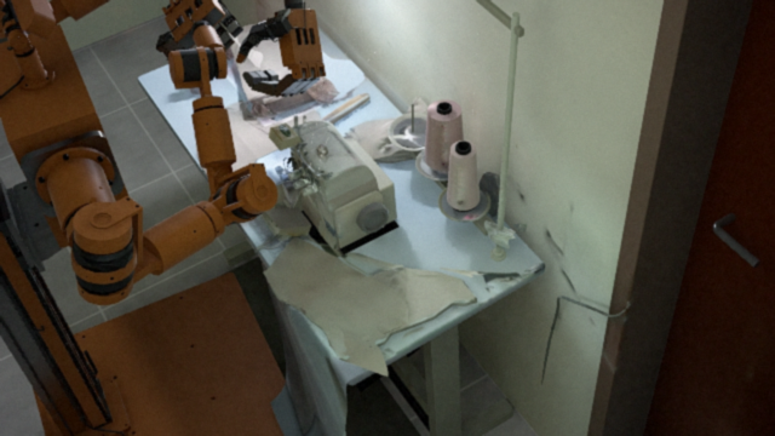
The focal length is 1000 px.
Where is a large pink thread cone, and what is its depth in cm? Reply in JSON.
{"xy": [437, 127], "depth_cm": 224.3}
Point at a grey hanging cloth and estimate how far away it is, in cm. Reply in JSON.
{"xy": [300, 338], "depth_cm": 225.6}
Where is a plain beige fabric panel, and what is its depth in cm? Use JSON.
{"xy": [321, 274], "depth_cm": 229.1}
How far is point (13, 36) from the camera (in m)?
1.74
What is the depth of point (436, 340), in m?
2.38
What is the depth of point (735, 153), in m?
1.82
